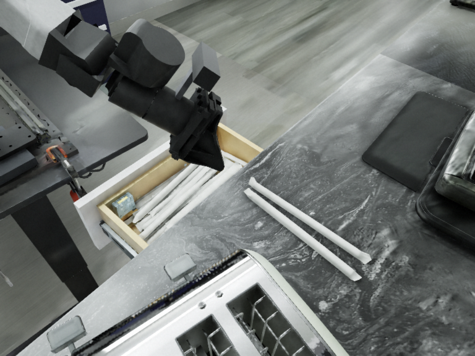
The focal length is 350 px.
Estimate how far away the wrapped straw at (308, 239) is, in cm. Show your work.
Physical size ≈ 23.2 cm
Edge pixels: (245, 189), (358, 279)
Size in the image = √((358 − 245)² + (279 − 189)²) = 144 px
Depth = focal length × physical size ÷ size in the image = 350 × 23.2 ÷ 144 = 56.4 cm
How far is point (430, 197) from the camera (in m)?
0.609
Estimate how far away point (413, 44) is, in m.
1.018
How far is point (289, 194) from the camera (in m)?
0.628
